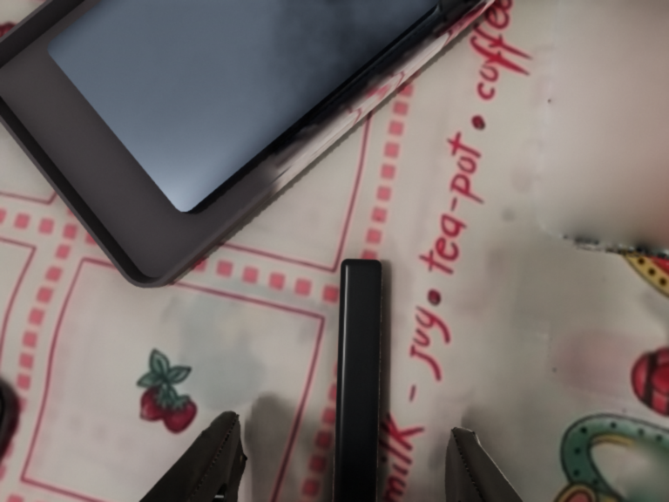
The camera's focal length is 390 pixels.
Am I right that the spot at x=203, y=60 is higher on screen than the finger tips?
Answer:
Yes
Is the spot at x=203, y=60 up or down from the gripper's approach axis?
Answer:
Up
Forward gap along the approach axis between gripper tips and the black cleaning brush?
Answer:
13 millimetres
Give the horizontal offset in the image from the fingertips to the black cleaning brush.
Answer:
Right by 4 millimetres
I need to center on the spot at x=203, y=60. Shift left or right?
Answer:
Left
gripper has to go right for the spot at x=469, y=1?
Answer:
Yes
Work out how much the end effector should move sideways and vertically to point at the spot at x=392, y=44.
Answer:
Right by 10 millimetres, up by 84 millimetres
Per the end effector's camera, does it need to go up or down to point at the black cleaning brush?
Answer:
Up
